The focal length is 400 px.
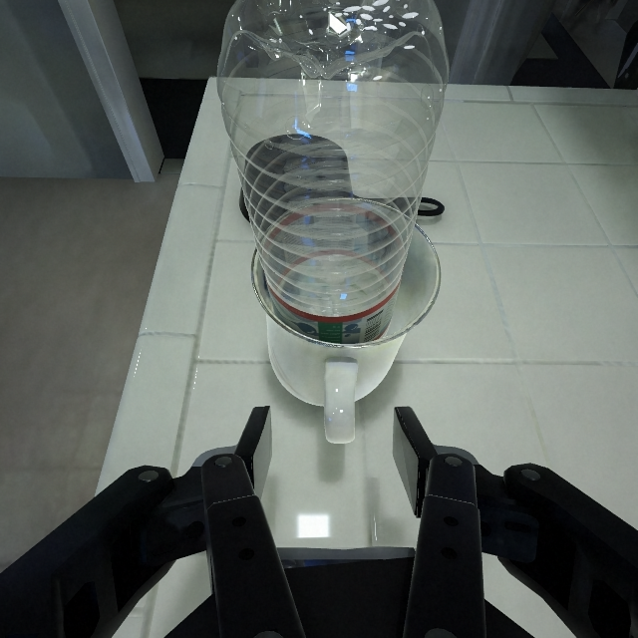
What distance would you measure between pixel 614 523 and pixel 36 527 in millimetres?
1303

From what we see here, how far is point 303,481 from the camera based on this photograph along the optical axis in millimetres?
229

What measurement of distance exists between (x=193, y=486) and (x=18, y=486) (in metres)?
1.287

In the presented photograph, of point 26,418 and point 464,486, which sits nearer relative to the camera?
point 464,486

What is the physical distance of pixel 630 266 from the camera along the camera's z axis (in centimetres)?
32.5

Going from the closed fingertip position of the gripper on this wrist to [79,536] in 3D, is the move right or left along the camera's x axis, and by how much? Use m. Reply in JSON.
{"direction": "left", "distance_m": 0.055}

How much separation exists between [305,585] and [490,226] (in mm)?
336

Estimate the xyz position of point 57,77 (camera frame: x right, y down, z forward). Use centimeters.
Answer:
(-90.7, -83.8, 138.3)

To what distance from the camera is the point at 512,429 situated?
0.249m

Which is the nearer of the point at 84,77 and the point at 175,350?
the point at 175,350

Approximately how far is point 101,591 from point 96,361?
1355mm

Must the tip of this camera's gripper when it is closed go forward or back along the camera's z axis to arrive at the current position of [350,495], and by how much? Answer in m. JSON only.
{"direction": "forward", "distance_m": 0.067}

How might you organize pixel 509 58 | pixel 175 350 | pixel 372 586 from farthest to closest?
pixel 509 58 → pixel 175 350 → pixel 372 586

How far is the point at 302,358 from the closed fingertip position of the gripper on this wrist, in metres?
0.041

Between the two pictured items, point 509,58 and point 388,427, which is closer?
point 388,427

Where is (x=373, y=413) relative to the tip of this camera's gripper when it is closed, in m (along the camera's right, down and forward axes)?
(0.029, 0.016, 0.094)

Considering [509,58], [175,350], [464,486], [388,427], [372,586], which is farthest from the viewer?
[509,58]

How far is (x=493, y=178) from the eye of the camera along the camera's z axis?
0.381 meters

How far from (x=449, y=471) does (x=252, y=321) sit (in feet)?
0.665

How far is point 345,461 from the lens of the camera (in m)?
0.236

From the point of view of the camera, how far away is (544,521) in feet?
0.334

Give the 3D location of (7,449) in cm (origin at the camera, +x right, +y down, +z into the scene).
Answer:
(-86.9, 36.3, 111.2)

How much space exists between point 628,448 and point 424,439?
7.86 inches

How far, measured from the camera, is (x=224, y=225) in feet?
1.106

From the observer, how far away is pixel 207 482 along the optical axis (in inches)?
3.96

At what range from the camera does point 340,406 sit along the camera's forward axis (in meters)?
0.160

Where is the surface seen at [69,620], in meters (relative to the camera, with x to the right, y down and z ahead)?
(-0.053, 0.064, 0.085)
